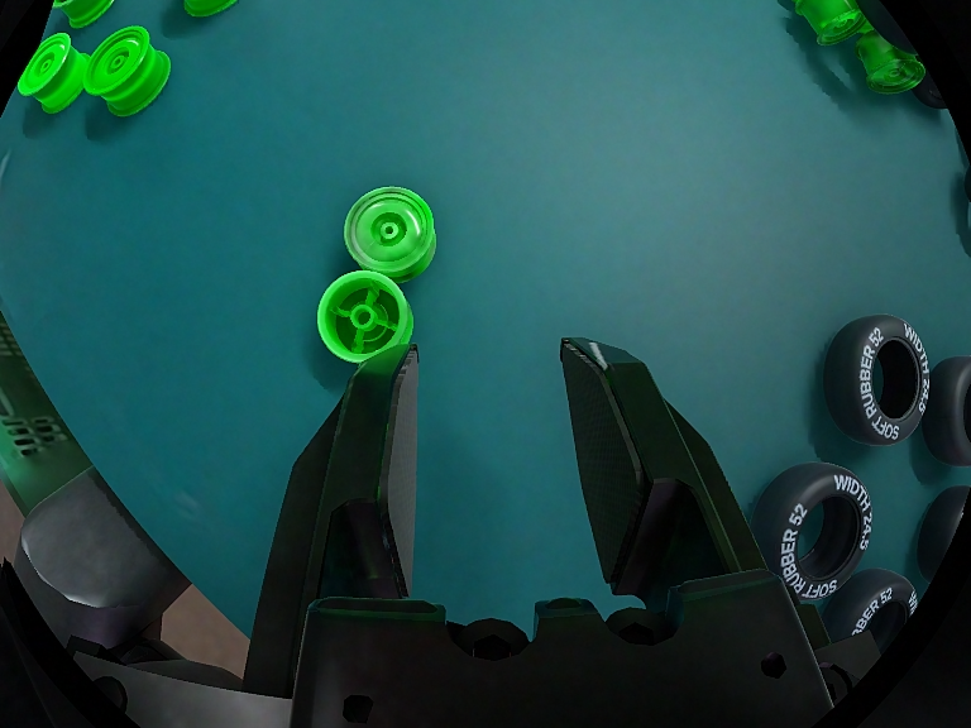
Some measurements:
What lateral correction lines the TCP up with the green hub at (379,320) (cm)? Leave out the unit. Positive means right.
-3
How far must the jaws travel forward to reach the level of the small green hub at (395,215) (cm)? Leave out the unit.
5
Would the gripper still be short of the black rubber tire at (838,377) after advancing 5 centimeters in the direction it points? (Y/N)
N.
